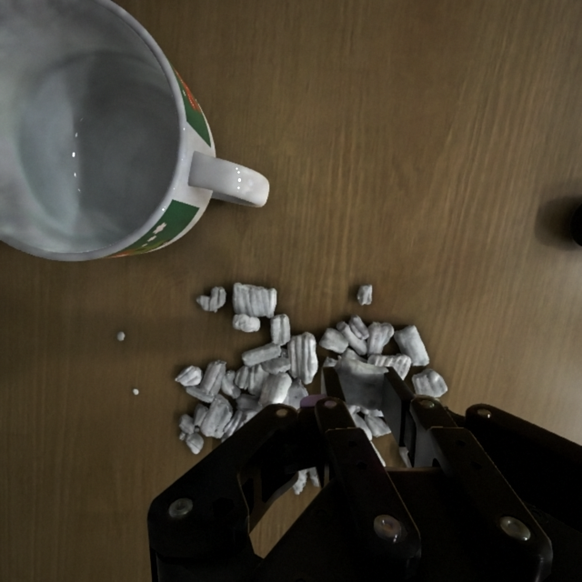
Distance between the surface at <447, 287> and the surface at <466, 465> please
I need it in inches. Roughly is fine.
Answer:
7 in or so.
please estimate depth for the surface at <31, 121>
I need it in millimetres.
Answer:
Approximately 190 mm.
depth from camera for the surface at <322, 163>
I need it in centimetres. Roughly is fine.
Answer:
23 cm from the camera.
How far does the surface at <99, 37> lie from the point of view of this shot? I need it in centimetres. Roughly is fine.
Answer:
About 17 cm.
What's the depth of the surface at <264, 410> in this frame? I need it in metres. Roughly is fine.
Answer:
I'd estimate 0.12 m.
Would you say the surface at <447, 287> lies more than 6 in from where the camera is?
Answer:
yes
